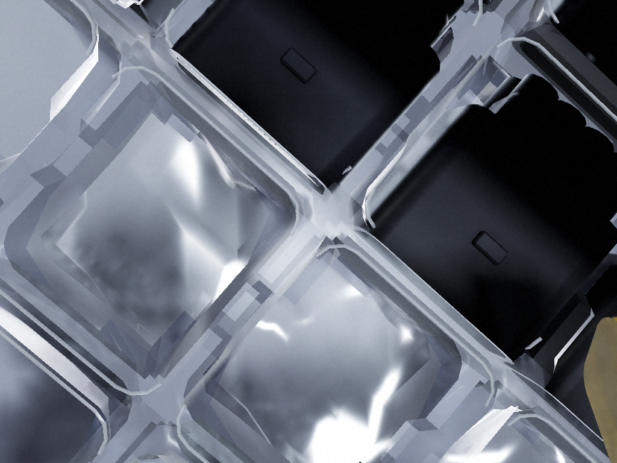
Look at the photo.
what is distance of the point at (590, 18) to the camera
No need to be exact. 6 inches
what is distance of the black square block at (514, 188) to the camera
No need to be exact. 6 inches
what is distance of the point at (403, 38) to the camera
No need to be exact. 6 inches
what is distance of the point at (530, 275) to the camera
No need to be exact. 6 inches
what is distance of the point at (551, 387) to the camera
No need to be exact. 6 inches
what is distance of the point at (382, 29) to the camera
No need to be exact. 6 inches
